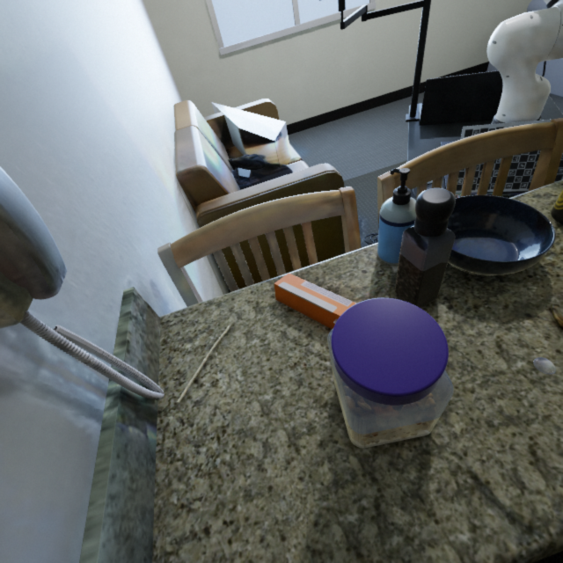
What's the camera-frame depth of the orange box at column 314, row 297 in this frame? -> 52.2cm
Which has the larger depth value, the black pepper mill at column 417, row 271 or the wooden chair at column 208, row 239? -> The wooden chair
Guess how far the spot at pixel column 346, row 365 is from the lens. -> 29.2cm
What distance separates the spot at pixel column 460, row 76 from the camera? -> 119.3cm
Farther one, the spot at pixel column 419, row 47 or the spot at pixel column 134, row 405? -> The spot at pixel column 419, row 47
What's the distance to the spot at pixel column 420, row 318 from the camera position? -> 31.1cm
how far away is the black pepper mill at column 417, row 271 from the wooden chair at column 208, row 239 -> 44.9cm
